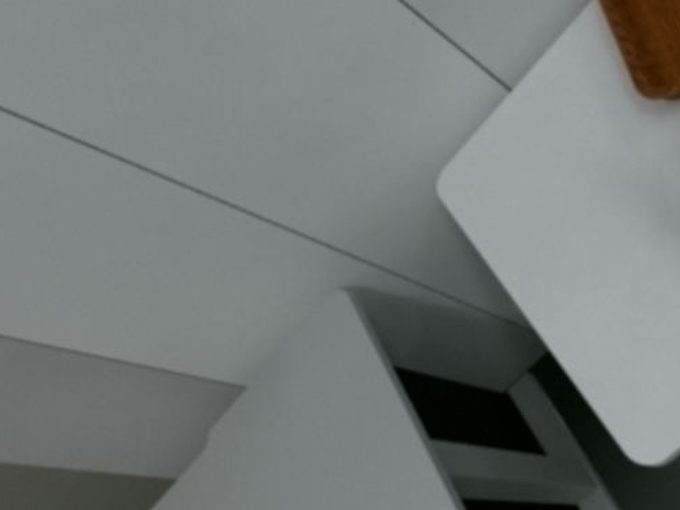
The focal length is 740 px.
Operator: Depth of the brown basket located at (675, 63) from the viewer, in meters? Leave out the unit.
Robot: 1.04
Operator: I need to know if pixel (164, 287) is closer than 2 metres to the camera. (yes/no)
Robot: yes
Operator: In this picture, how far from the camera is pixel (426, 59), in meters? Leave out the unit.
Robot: 1.20
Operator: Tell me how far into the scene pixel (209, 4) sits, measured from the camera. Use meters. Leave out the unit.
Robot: 1.05
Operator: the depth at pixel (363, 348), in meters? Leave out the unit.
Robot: 1.37
